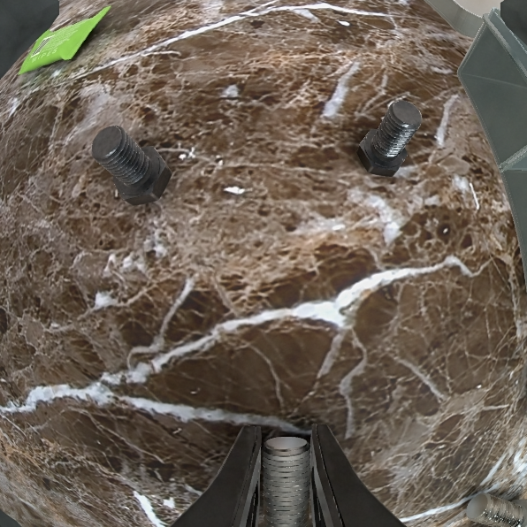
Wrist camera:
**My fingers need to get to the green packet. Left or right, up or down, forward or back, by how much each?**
Estimate: 0.144 m to the left, 0.185 m up and 0.090 m forward.

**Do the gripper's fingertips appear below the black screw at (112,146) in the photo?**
Yes.

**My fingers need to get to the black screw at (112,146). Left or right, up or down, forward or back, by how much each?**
Estimate: 0.054 m to the left, 0.097 m up and 0.019 m forward.

